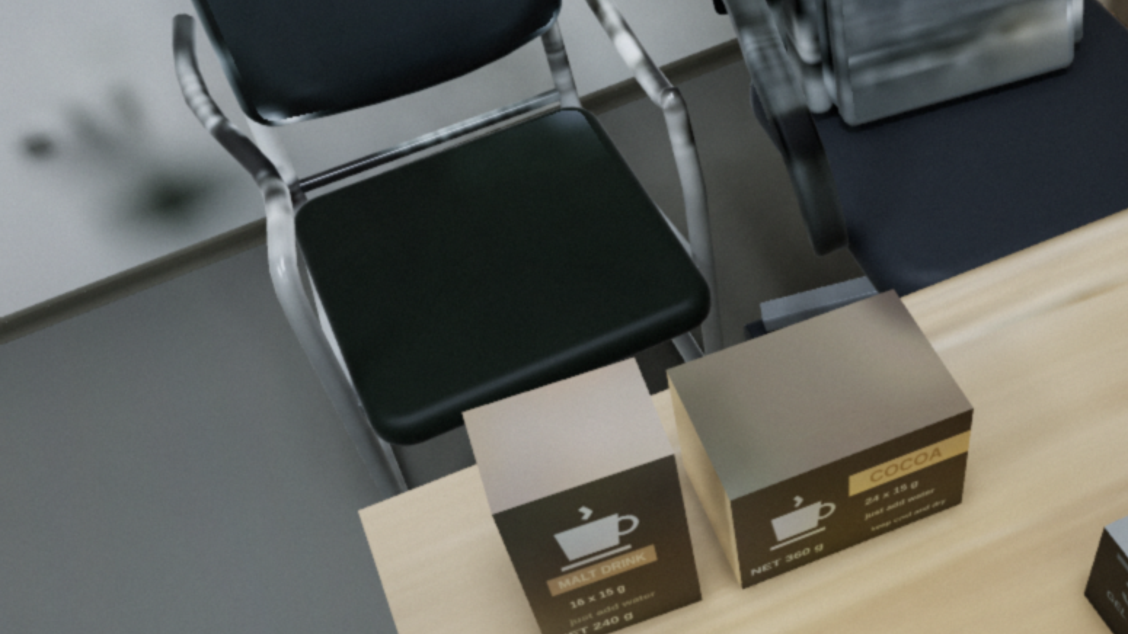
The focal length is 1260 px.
Query: How wide must the gripper open to fit around the brown printed box at pixel (869, 436) (inches)? Number only.
Result: 6.7
Query: How wide does the hand have to open to take the upright brown box at pixel (587, 519) (inches)? Number only.
Result: 3.7
Query: Camera distance of the upright brown box at pixel (587, 519) (inches)? Number only.
Result: 25.8
